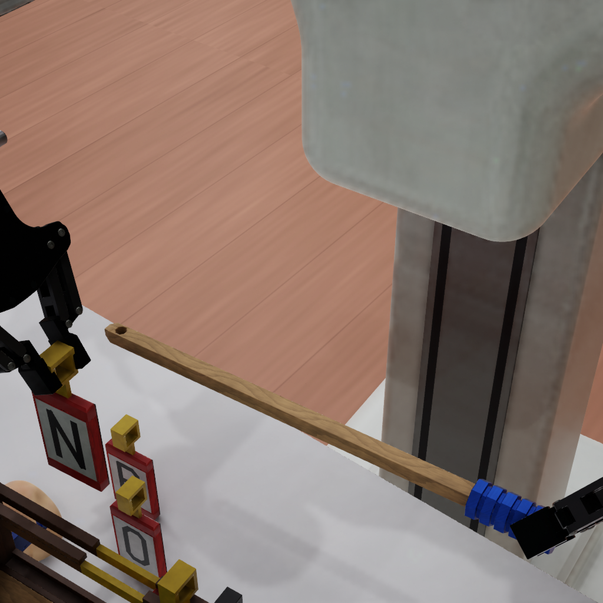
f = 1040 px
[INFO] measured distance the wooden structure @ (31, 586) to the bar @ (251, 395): 0.224 meters
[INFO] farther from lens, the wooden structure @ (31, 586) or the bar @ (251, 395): The wooden structure
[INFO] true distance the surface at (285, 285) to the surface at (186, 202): 0.394 meters
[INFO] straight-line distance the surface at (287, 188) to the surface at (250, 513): 1.744 meters
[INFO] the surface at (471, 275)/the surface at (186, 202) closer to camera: The surface at (471, 275)
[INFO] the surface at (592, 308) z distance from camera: 1.040 meters
